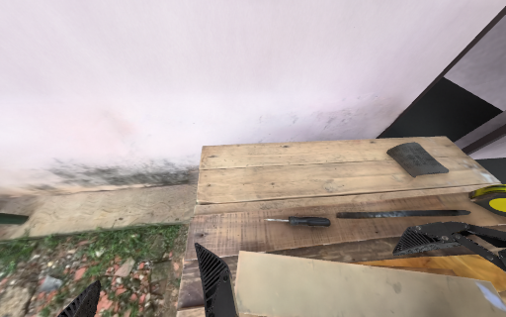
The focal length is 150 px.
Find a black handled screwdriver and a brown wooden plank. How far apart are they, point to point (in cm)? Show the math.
Black handled screwdriver: pixel (302, 220), depth ≈ 32.1 cm
Brown wooden plank: pixel (221, 230), depth ≈ 31.9 cm
Gap across the image ≈ 17.2 cm
Depth gap = 32.1 - 31.9 = 0.2 cm
Straight-line distance = √(gap across the image² + depth gap²) = √(17.2² + 0.2²) = 17.2 cm
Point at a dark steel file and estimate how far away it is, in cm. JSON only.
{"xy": [453, 213], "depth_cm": 36.1}
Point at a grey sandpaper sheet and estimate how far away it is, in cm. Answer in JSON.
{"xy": [418, 158], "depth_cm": 48.2}
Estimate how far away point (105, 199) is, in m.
1.191
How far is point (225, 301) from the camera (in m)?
0.128
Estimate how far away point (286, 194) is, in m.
0.392
